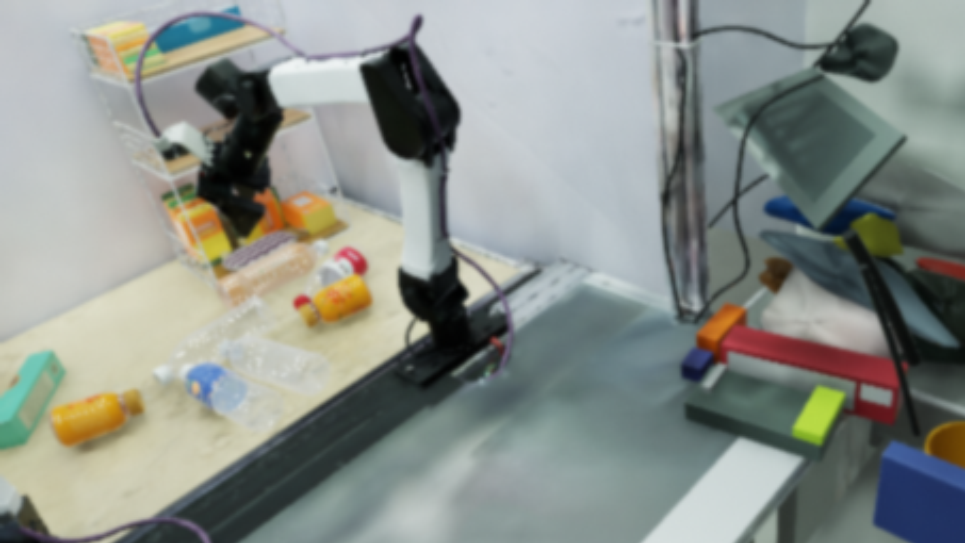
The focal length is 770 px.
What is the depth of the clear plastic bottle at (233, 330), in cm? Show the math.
True size ≈ 18.7 cm
Endpoints: (168, 371), (270, 308)
Apparent size = √((270 − 168)² + (371 − 308)²) = 120 px
Distance = focal length × true size ÷ apparent size = 770 × 18.7 ÷ 120 = 120.0 cm
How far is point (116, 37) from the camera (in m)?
1.284
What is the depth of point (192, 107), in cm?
157.0
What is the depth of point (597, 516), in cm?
89.0
